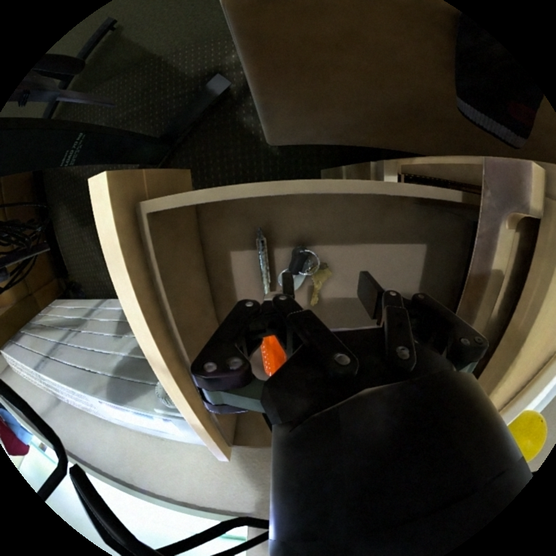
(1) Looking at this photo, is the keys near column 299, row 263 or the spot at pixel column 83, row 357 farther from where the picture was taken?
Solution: spot at pixel column 83, row 357
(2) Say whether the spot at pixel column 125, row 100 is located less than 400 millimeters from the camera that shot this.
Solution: no
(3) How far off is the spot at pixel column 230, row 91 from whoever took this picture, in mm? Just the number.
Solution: 553
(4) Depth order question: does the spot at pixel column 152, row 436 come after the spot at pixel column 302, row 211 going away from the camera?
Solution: yes
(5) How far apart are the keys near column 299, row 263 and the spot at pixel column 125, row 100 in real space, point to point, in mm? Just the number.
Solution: 967
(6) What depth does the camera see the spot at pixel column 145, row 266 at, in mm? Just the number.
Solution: 141
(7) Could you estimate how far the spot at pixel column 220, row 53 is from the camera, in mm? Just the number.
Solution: 479
